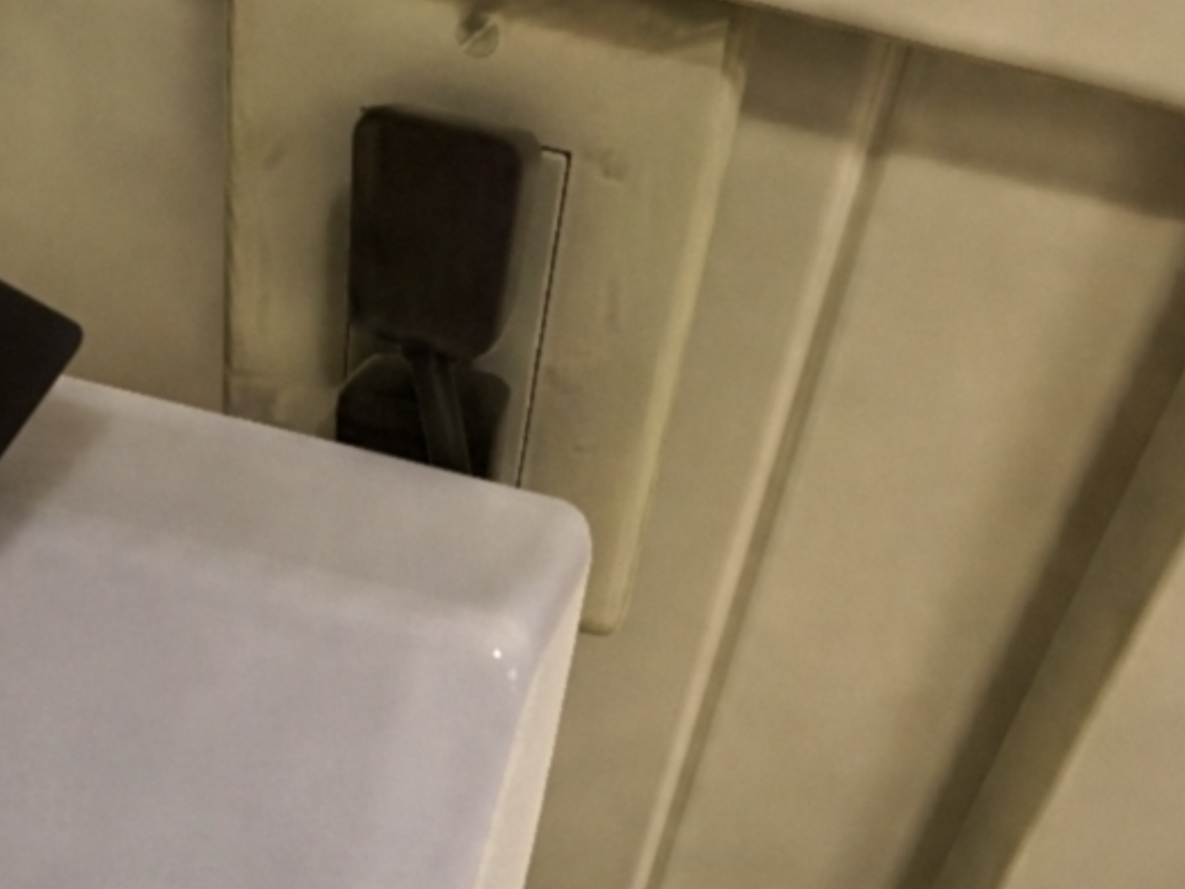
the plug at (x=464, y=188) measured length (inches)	1.5
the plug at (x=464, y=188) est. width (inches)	1.0
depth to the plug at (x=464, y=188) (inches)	4.9
